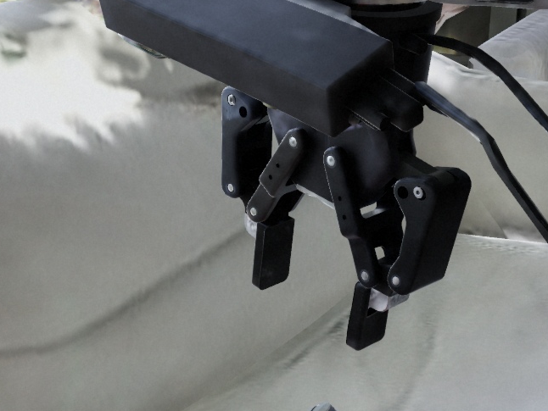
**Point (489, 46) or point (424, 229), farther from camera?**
Point (489, 46).

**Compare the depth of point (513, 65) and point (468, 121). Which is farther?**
Point (513, 65).

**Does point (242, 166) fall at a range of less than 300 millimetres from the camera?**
No.

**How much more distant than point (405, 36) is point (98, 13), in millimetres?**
About 371 millimetres.

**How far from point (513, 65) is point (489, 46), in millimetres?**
About 54 millimetres.

